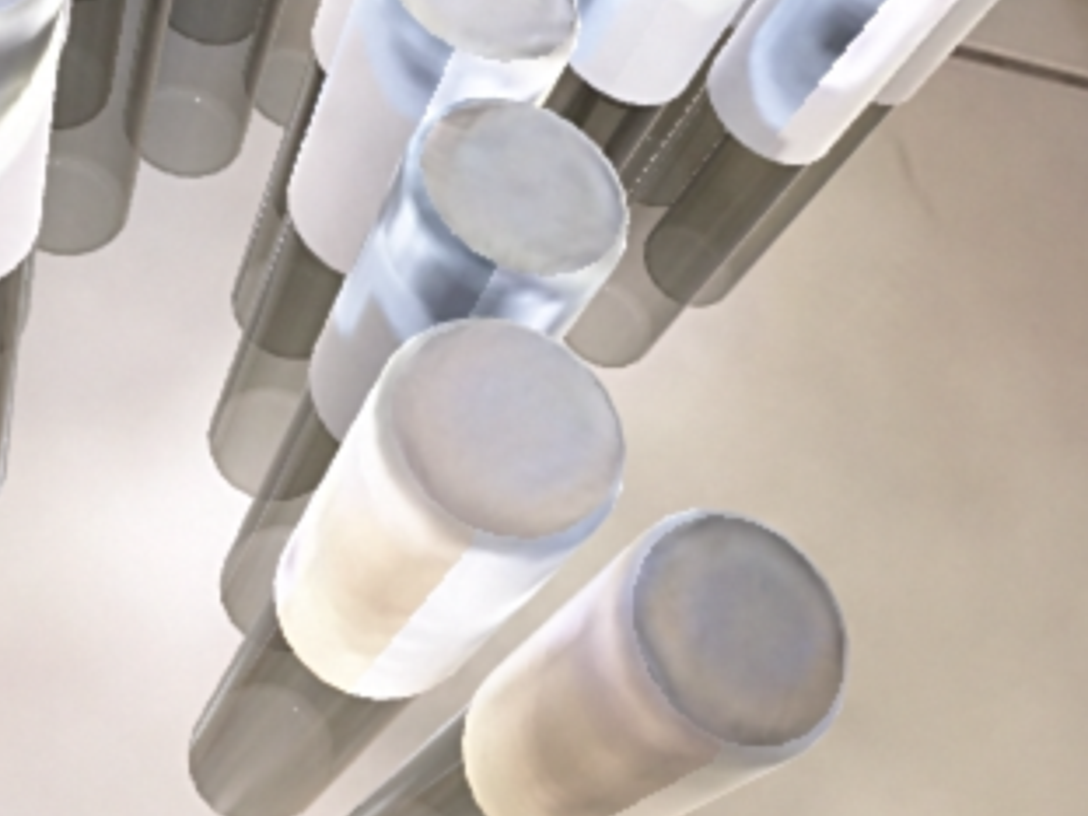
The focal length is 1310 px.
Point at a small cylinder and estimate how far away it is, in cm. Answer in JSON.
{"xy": [827, 36], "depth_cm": 13.9}
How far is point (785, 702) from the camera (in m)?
0.083
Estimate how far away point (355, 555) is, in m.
0.088
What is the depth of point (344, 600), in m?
0.092
